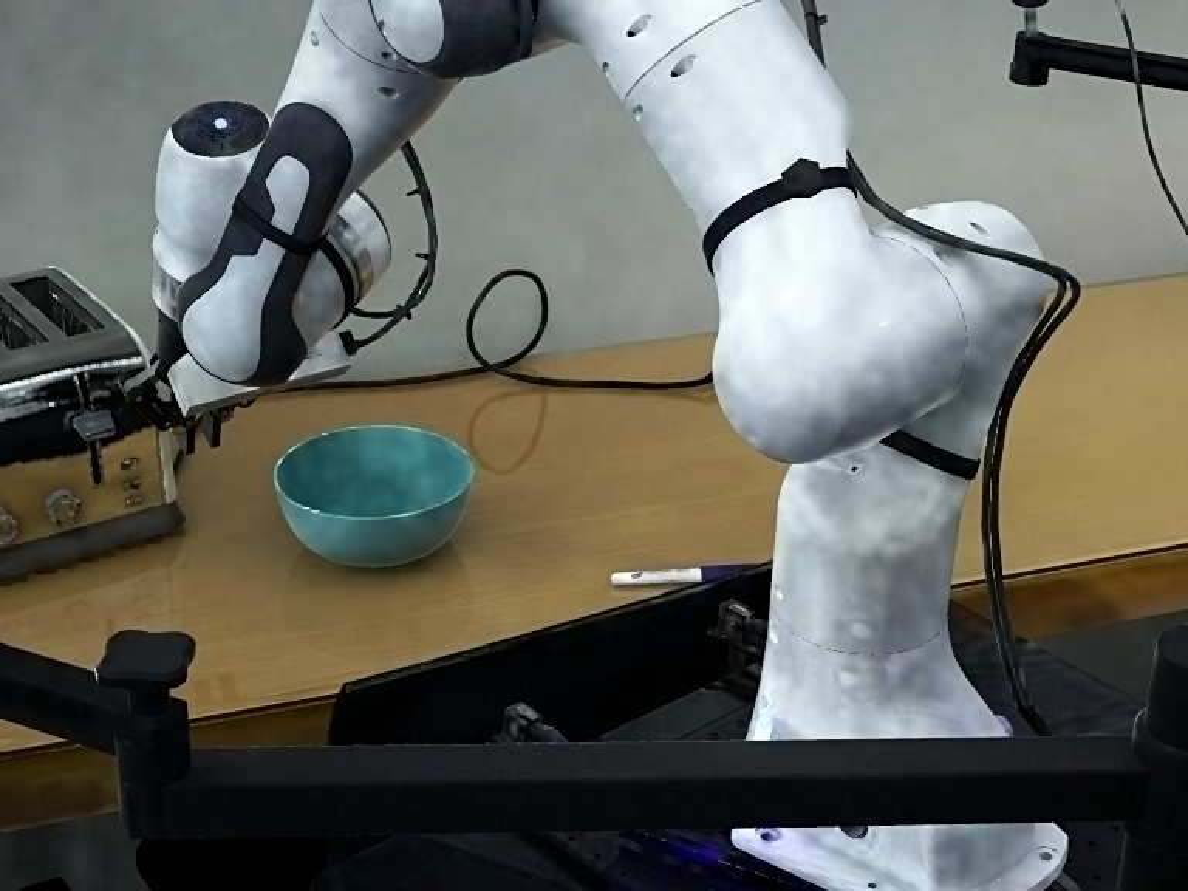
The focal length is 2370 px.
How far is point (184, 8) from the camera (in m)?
2.17
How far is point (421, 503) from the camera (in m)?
2.13
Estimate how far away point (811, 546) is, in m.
1.41
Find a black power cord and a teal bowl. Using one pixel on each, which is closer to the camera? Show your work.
Black power cord: at (604, 384), depth ≈ 237.7 cm
Teal bowl: at (376, 522), depth ≈ 198.3 cm
Compare the depths: 198.3 < 237.7
Closer to the camera: teal bowl
